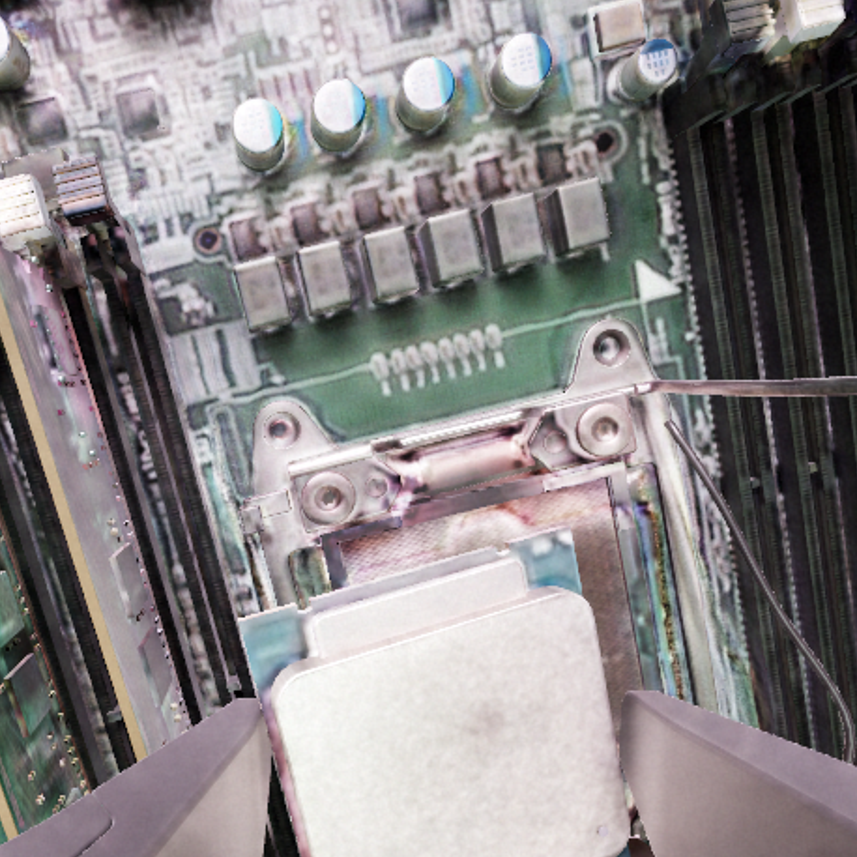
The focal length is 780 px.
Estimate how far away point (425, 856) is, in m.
0.100
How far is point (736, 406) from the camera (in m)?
0.131
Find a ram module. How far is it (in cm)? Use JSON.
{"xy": [92, 479], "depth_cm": 11.4}
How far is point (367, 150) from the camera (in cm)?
12.6
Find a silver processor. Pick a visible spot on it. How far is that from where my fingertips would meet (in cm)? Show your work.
Where the fingertips would meet: at (439, 733), depth ~ 10.7 cm
Silver processor: at (474, 717), depth ~ 9.8 cm
Ahead = object depth - fingertip depth = 9.8 - 10.7 = -0.9 cm
Right of the fingertips ~ 0.3 cm
Down from the fingertips ~ -0.4 cm
Straight-line distance = sqrt(ahead**2 + right**2 + down**2) = sqrt((-0.9)**2 + 0.3**2 + (-0.4)**2) = 1.0 cm
